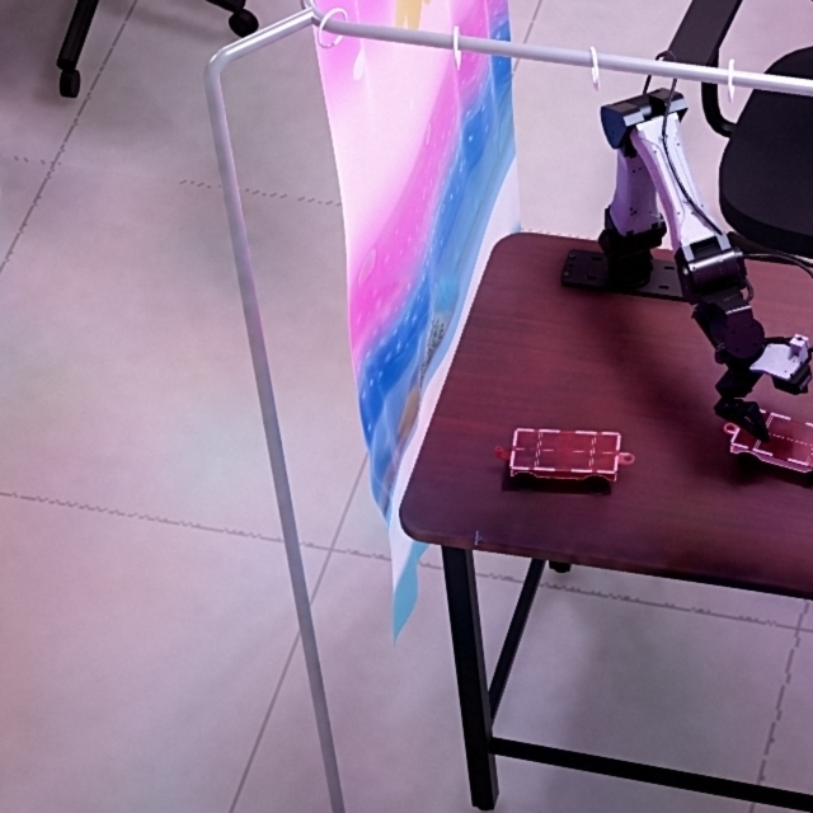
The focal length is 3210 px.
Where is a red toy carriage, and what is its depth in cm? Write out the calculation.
Location: (539, 459)
Edges: (498, 458), (632, 463)
Size in pixels = sqrt((632 - 498)**2 + (463 - 458)**2) = 134 px
Actual size ~ 18.9 cm
Depth = focal length * actual size / size in pixels = 3210 * 18.9 / 134 = 452.8 cm
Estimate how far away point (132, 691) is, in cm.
526.1
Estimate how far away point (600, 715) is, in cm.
514.8
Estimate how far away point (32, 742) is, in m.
5.21
